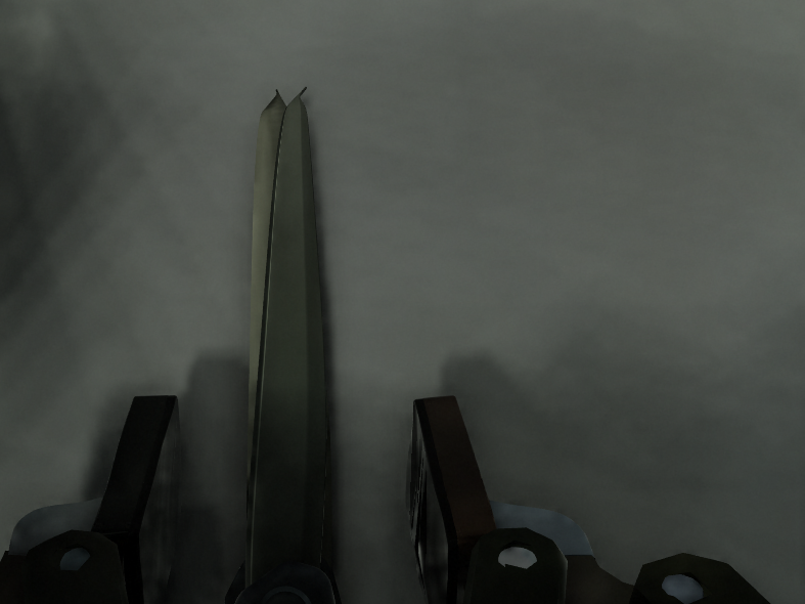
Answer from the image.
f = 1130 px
lens-to-point column 409, row 50 distance (mm) = 222
point column 409, row 50 left-right relation to gripper = right
Vertical direction from the gripper axis to point column 409, row 50 in wrist view = up
